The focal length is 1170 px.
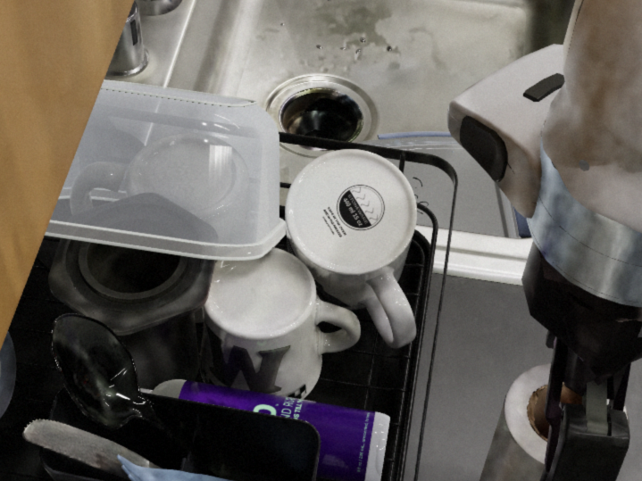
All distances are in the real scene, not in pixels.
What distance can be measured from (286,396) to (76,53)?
0.477 meters

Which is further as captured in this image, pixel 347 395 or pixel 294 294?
pixel 347 395

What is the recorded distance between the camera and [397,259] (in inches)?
29.65

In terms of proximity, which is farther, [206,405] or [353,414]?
[353,414]

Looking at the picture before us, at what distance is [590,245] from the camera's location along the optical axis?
44.4cm

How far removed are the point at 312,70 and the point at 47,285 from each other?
46.2 cm

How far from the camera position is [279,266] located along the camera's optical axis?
0.762 meters

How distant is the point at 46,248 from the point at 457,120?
19.42 inches

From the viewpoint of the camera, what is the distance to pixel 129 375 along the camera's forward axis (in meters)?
0.666

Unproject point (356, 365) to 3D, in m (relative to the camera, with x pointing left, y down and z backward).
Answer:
(-0.026, 0.091, -0.849)

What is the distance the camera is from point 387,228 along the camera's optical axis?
29.61 inches

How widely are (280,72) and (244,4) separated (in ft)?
0.344

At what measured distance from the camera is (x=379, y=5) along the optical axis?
4.285ft

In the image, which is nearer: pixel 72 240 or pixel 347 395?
pixel 72 240

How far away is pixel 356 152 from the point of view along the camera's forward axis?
0.765 meters

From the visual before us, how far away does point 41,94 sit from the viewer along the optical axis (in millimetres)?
281

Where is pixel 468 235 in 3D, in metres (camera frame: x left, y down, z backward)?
(-0.119, -0.004, -0.947)
